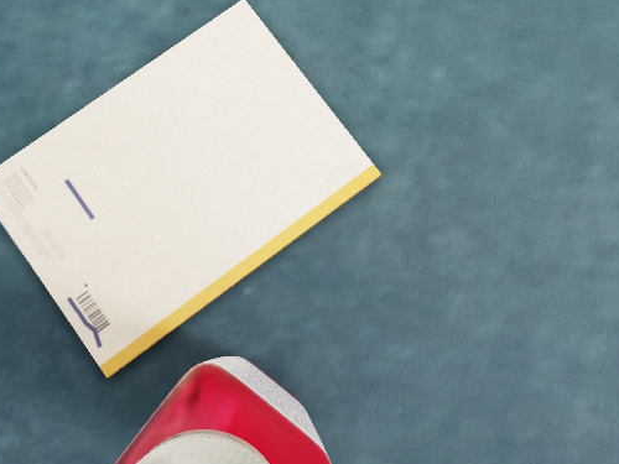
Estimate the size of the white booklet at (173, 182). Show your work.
Actual size ≈ 20.6 cm
Opposite edges: (40, 280), (309, 83)
Size in the image = sqrt((309 - 40)^2 + (280 - 83)^2) = 333 px
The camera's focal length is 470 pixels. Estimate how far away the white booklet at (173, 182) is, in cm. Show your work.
Depth = focal length * actual size / size in the image = 470 * 20.6 / 333 = 29.1 cm
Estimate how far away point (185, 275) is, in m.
0.282
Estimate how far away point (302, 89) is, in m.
0.298
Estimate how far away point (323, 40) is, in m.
0.307
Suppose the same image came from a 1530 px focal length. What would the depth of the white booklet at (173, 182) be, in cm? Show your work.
Depth = focal length * actual size / size in the image = 1530 * 20.6 / 333 = 94.6 cm
